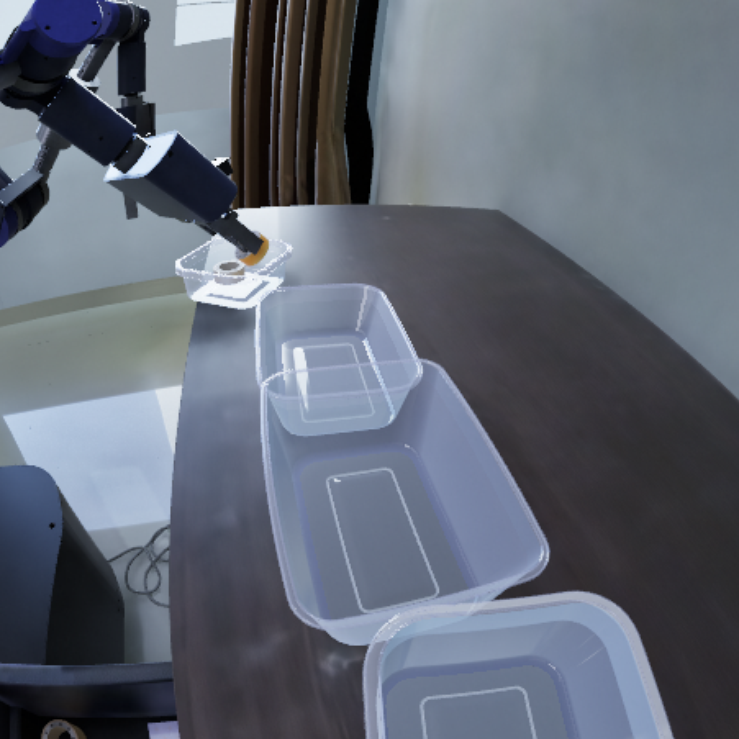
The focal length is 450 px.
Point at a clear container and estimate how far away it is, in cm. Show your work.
Location: (364, 559)
Opposite edges: (343, 363), (429, 604)
Span in pixels = √((429 − 343)² + (604 − 363)²) = 256 px
Physical span ≈ 16.1 cm
Depth = focal length × physical span ÷ span in pixels = 450 × 16.1 ÷ 256 = 28.3 cm
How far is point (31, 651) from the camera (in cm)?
37.7
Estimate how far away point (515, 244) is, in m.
0.764
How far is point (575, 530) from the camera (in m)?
0.295
